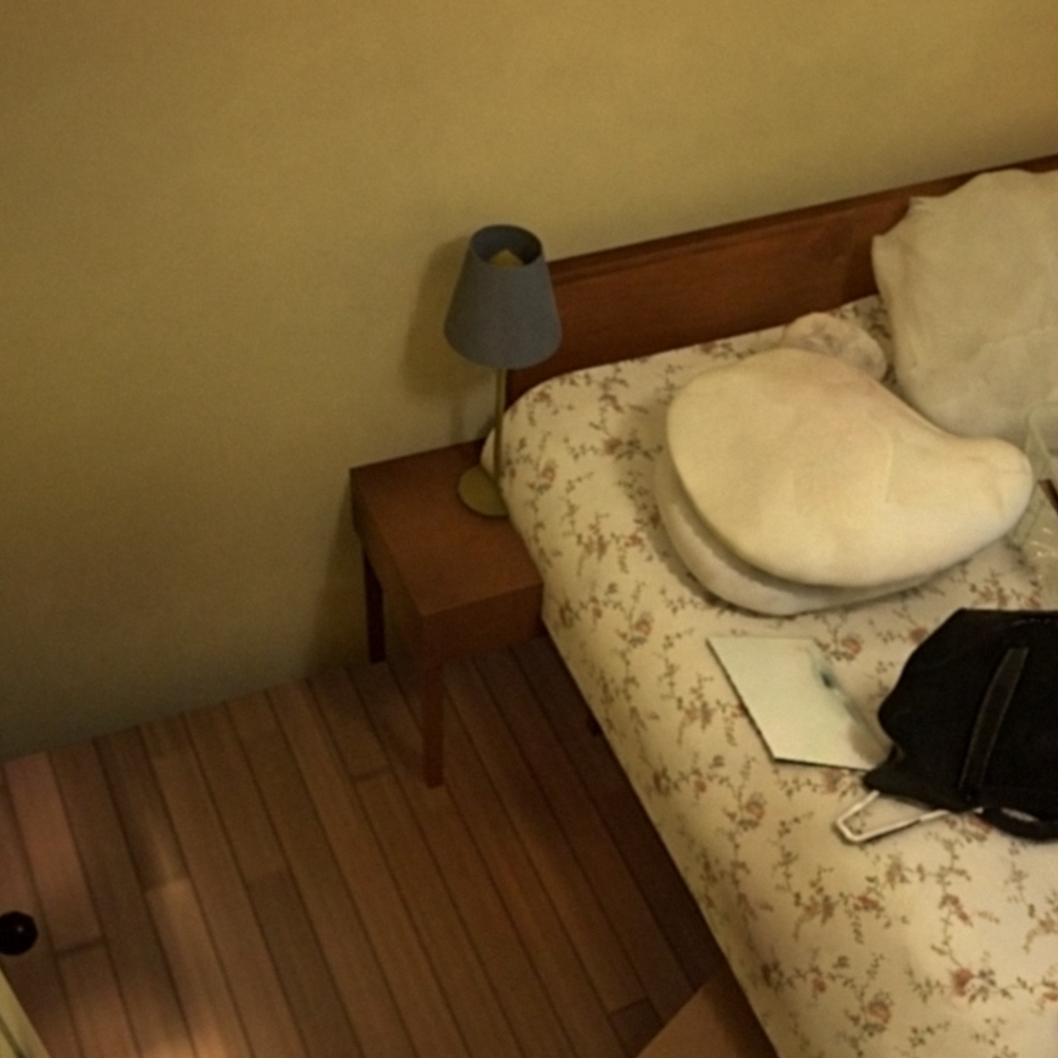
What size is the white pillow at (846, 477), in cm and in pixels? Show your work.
Real span ≈ 48.6 cm
Opposite edges: (707, 370), (957, 563)
Span in pixels = √((957 - 707)² + (563 - 370)²) = 316 px
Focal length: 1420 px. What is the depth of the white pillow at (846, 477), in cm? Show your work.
Depth = focal length · real span / span in pixels = 1420 · 48.6 / 316 = 218.4 cm
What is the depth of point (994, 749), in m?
1.93
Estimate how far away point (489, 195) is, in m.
2.19
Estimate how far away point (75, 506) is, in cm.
228.4
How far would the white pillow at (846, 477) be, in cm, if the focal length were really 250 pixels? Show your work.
Depth = focal length · real span / span in pixels = 250 · 48.6 / 316 = 38.4 cm
